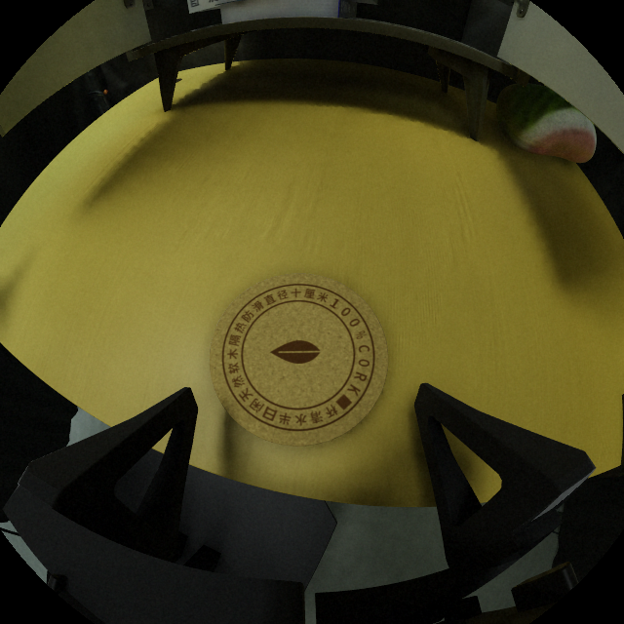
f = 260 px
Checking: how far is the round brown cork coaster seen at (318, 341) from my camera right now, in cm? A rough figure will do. 14 centimetres from the camera.
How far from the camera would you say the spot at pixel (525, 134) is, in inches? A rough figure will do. About 10 inches from the camera.
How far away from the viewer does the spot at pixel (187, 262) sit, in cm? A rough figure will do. About 17 centimetres.
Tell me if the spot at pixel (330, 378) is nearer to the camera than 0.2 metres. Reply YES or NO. YES
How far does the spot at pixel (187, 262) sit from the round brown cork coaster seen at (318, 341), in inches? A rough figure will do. It's about 4 inches.
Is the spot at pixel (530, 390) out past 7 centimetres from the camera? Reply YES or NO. YES
